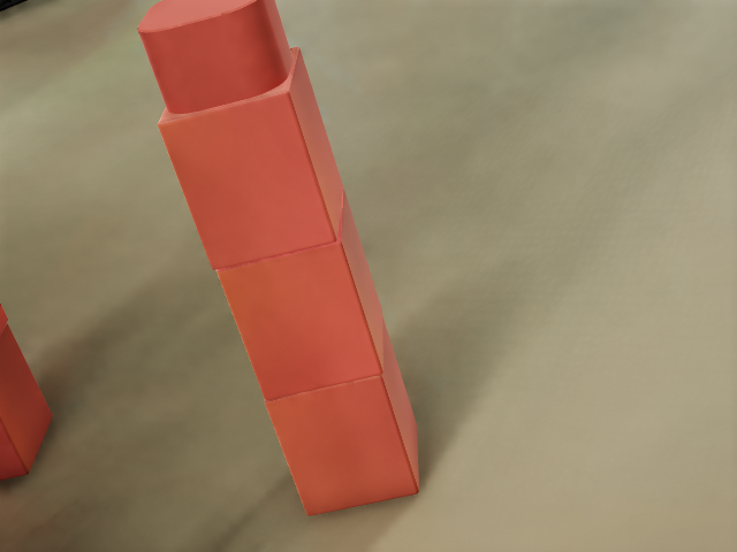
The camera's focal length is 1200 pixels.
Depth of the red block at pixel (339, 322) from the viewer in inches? approx. 11.4 inches
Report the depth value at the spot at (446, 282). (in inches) approx. 16.2 inches
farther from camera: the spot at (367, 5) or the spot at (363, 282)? the spot at (367, 5)
